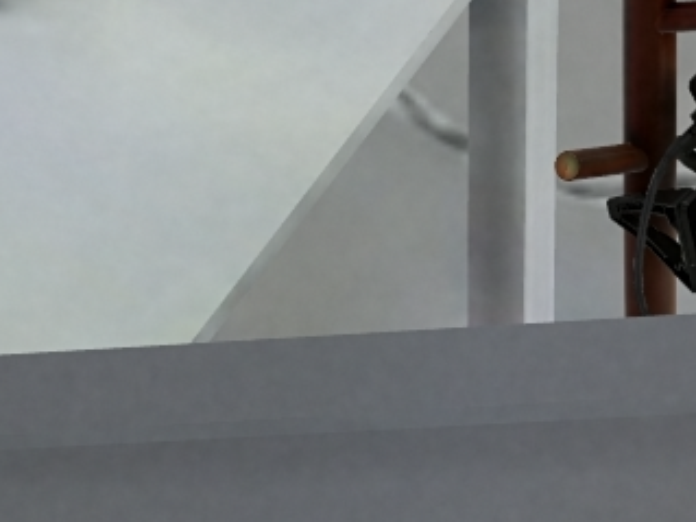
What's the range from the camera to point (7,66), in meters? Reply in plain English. I'd say 4.37m.
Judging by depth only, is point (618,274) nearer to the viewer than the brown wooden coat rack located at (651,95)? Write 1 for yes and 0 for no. 0
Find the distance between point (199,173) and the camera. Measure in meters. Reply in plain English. Somewhere near 4.29m.
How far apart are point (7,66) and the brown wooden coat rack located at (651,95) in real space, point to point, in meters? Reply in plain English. Approximately 0.46m.
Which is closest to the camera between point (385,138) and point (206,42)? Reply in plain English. Looks like point (206,42).
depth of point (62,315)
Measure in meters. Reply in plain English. Roughly 4.20m from the viewpoint.
